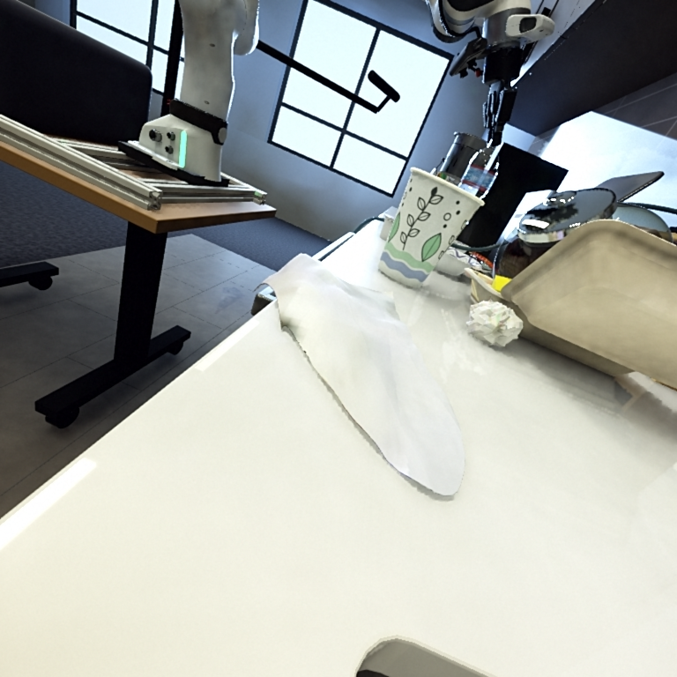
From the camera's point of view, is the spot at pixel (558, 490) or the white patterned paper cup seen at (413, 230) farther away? the white patterned paper cup seen at (413, 230)
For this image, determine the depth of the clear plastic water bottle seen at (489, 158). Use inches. approx. 30.3 inches
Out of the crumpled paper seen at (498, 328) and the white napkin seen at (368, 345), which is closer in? the white napkin
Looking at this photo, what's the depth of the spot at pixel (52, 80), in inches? approx. 29.5 inches
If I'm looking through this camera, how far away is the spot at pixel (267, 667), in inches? approx. 2.6 inches
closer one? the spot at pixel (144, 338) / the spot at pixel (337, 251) the spot at pixel (337, 251)
